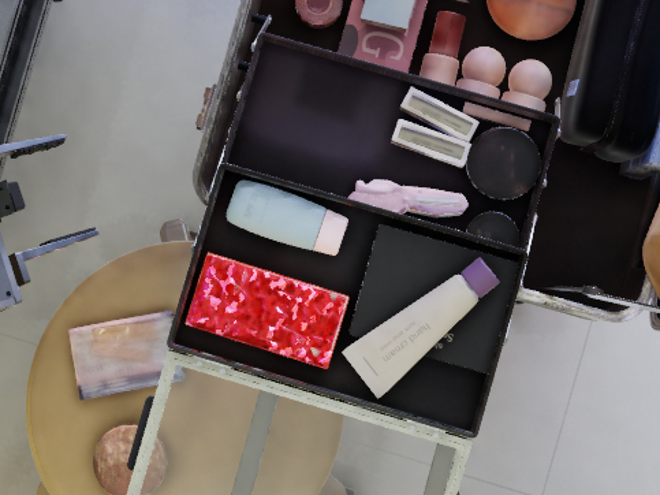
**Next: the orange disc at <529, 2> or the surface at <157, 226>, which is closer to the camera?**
The orange disc at <529, 2> is closest.

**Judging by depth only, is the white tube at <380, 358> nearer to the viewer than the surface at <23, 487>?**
Yes

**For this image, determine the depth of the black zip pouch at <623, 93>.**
I'd estimate 1.33 meters.

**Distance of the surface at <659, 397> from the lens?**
It's 1.99 meters away.

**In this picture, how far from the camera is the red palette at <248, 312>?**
1.31 meters, roughly.

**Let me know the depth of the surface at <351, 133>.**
Approximately 1.37 meters.

